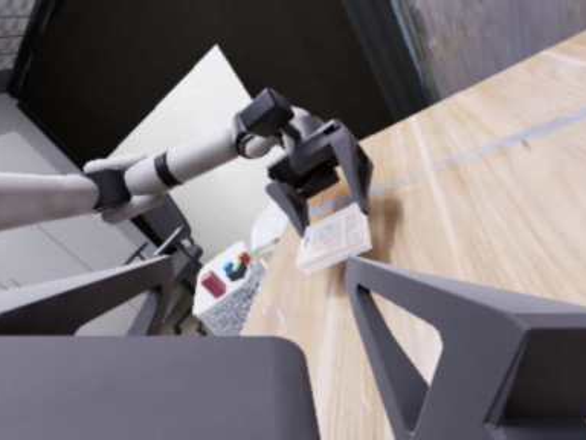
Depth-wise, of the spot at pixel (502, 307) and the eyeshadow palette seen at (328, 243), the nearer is the spot at pixel (502, 307).
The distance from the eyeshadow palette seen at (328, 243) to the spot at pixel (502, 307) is 190 mm.
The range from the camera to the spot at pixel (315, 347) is 224 mm.
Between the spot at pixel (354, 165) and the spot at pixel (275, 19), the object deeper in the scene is the spot at pixel (275, 19).
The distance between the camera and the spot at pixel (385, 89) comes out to 1490 mm.
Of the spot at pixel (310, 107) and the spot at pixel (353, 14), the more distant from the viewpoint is the spot at pixel (310, 107).
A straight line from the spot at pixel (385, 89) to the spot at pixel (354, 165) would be 1451 mm long.
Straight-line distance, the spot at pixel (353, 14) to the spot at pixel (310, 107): 505 mm.
